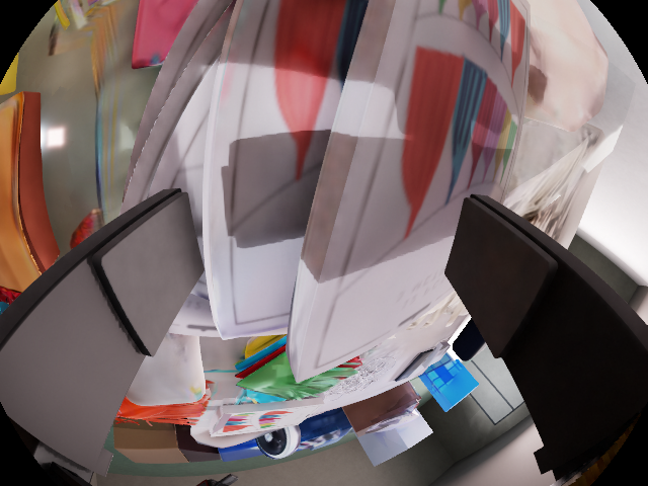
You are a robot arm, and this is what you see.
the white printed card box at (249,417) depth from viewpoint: 0.453 m.
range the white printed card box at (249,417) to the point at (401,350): 0.418 m.
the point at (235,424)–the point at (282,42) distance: 0.656 m.
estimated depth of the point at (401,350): 0.597 m.
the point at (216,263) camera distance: 0.099 m.
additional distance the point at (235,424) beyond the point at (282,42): 0.375 m.
